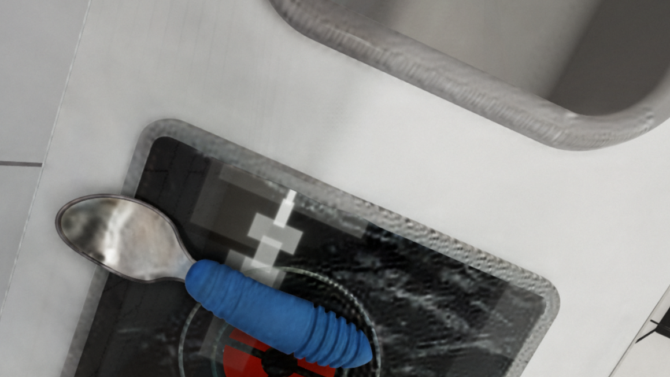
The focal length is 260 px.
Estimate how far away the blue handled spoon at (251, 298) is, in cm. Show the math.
Actual span: about 13.3 cm
Edge pixels: (64, 205), (371, 358)
Span in pixels = sqrt((371 - 64)^2 + (358 - 205)^2) = 343 px
Depth = focal length * actual span / span in pixels = 260 * 13.3 / 343 = 10.1 cm
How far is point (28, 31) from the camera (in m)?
0.085
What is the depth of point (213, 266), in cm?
10.1
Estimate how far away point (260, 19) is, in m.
0.100
